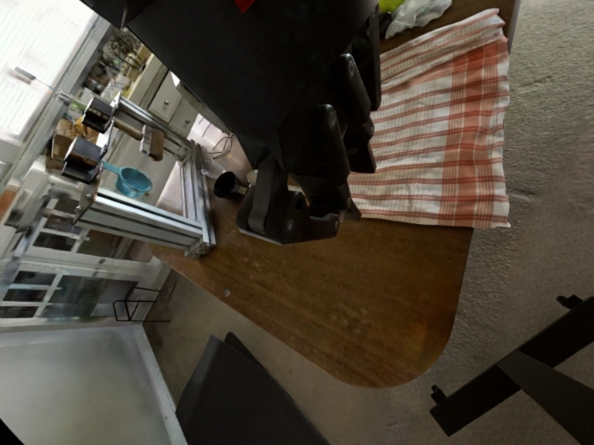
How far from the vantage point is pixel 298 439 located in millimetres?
1009

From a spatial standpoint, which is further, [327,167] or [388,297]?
[388,297]

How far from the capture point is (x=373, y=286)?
33.3 centimetres

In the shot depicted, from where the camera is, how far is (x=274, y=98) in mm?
60

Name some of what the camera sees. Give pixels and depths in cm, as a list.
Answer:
- clear cup (214,166): 60.0 cm
- blue measuring cup (131,184): 53.2 cm
- small black container (222,188): 61.6 cm

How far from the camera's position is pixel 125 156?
5.202 ft

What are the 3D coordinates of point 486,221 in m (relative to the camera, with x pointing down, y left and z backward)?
(-0.002, -0.250, -0.278)

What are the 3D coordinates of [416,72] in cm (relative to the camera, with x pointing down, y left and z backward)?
(-29.0, -23.1, -40.7)

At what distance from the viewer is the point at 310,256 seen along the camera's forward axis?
40.9 cm

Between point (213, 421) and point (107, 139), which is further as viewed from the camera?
point (213, 421)

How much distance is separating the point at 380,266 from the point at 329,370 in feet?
0.590

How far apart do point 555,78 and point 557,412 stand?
134.3cm

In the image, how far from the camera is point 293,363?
1.170 meters

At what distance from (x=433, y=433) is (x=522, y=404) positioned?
1.040 feet

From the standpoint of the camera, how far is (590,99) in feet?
2.829

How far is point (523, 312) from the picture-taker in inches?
30.49

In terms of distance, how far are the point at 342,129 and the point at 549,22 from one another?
177.8 cm
